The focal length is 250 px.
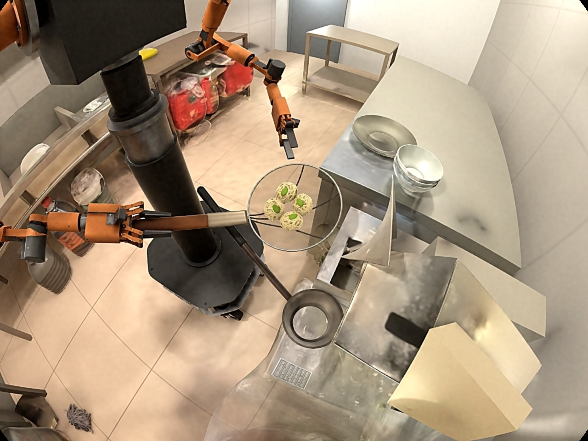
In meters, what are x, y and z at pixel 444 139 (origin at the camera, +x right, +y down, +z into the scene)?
(0.715, -0.385, 0.990)

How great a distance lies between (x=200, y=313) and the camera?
1253 mm

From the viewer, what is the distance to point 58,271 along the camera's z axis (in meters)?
1.126

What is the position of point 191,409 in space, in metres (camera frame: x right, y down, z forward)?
(-0.530, 0.974, 0.949)

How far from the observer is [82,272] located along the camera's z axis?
129.0 centimetres

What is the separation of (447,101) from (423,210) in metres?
1.072

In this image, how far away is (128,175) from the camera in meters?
1.801

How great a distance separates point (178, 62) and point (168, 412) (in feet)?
7.307

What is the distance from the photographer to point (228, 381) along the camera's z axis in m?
1.059

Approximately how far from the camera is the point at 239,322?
124.5cm

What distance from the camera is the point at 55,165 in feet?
3.075

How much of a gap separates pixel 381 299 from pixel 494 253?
652mm

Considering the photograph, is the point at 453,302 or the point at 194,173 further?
the point at 194,173

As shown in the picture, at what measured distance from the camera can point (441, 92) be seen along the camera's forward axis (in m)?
1.335

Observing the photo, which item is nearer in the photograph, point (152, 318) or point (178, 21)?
point (178, 21)

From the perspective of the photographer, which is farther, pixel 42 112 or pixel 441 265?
pixel 42 112

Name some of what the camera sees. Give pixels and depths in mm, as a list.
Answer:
- long handled ladle (330, 313): 643 mm
- red sack (189, 104): 1716 mm

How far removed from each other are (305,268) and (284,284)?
163 mm
